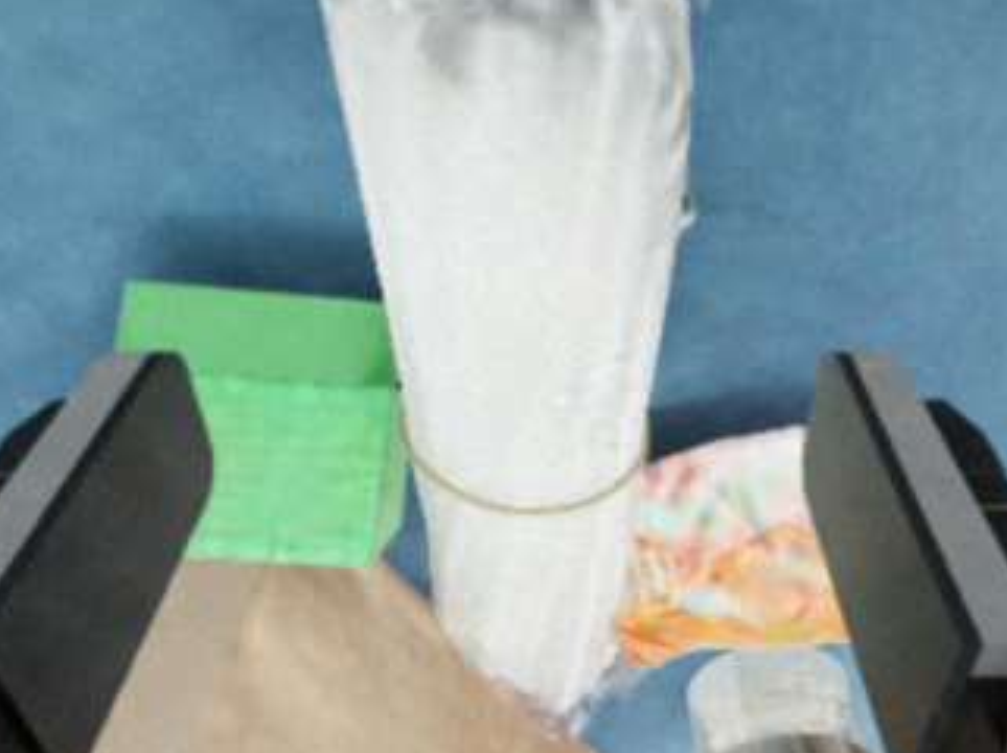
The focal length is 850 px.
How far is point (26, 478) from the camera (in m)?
0.076
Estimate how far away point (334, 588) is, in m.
0.237
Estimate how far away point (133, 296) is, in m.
0.181
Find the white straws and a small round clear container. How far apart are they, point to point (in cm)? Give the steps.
White straws: at (465, 64), depth: about 10.6 cm
Small round clear container: at (798, 679), depth: about 27.6 cm
Offset across the image: about 18.3 cm
Depth offset = 27.6 - 10.6 = 17.0 cm
Total distance = sqrt(offset across the image^2 + depth offset^2) = sqrt(18.3^2 + 17.0^2) = 25.0 cm
